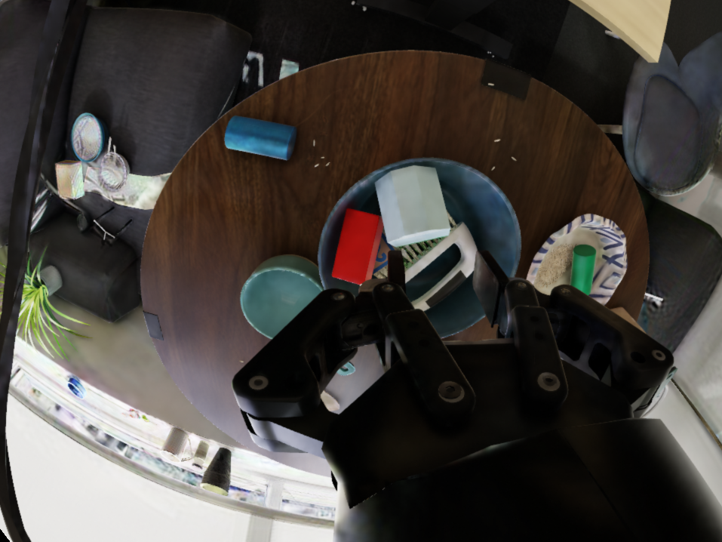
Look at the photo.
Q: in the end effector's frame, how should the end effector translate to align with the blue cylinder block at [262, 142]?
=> Shift it 131 mm to the left and 58 mm up.
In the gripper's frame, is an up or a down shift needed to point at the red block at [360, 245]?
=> For pointing at the red block at [360, 245], the required vertical shift in the end effector's frame is down.
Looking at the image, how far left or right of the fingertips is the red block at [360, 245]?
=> 47 mm to the left to line up with the red block at [360, 245].
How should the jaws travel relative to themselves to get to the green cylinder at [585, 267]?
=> That's 205 mm to the right, 71 mm down and 139 mm forward.
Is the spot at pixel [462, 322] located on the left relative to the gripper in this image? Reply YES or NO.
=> NO.
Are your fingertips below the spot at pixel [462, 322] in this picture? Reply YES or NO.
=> NO.
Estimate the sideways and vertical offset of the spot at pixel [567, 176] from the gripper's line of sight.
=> 172 mm to the right and 27 mm up, roughly.
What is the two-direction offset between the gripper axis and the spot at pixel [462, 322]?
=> Aligning the claw with the spot at pixel [462, 322] in the gripper's frame takes 50 mm to the right and 112 mm down.
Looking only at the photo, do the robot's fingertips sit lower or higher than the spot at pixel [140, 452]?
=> The robot's fingertips are higher in the photo.
